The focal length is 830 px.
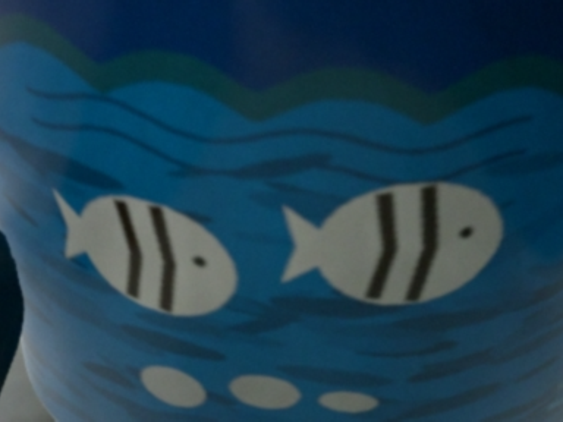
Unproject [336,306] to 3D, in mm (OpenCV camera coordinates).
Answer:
(6, 11, 96)

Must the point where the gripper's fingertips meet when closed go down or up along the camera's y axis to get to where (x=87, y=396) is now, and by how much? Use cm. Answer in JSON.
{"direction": "down", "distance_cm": 1.8}

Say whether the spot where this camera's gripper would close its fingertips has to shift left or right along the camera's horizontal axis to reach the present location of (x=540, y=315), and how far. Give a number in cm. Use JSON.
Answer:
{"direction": "right", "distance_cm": 2.2}

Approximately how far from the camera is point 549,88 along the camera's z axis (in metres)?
0.08

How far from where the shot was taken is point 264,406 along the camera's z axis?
0.11 metres

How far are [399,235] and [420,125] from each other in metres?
0.01

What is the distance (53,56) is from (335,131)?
31mm

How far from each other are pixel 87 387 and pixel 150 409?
0.039 feet

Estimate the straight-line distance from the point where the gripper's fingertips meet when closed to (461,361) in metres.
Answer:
0.02

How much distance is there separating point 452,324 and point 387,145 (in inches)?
1.11

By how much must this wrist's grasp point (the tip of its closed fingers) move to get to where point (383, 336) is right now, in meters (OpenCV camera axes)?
(0.002, 0.006, 0.003)

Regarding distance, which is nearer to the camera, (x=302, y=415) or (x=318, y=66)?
(x=318, y=66)

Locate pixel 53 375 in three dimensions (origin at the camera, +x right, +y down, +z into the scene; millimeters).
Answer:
(-35, 26, 129)

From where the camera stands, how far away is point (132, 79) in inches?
3.28

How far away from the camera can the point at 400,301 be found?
96 millimetres

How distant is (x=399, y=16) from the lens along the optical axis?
0.07 m

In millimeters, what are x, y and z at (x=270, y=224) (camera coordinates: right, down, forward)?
(-1, 1, 90)

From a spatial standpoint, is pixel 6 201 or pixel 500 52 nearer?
pixel 500 52

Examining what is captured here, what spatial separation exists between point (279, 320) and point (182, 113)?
0.03 meters

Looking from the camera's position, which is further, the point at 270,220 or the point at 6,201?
the point at 6,201

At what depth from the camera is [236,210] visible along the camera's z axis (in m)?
0.09

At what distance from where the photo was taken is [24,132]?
0.10 metres

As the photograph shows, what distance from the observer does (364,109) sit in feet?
0.26

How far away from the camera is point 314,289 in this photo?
9.5 cm
